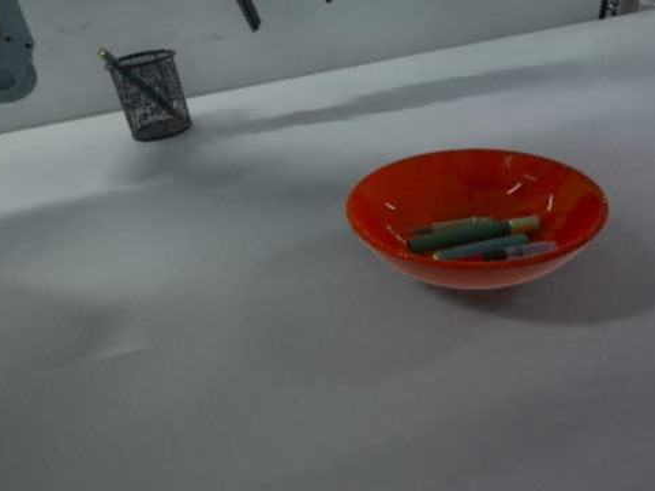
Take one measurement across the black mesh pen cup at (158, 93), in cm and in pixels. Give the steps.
True size: about 8.2 cm
Opposite edges: (120, 103), (182, 88)
Size in the image = sqrt((182 - 120)^2 + (103 - 88)^2) = 64 px
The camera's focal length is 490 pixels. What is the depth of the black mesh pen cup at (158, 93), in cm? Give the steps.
Depth = focal length * true size / size in the image = 490 * 8.2 / 64 = 62.8 cm
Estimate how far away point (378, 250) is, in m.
0.278
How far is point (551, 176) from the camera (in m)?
0.331
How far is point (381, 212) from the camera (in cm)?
35.1
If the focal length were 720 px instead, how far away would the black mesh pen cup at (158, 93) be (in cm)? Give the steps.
Depth = focal length * true size / size in the image = 720 * 8.2 / 64 = 92.2 cm
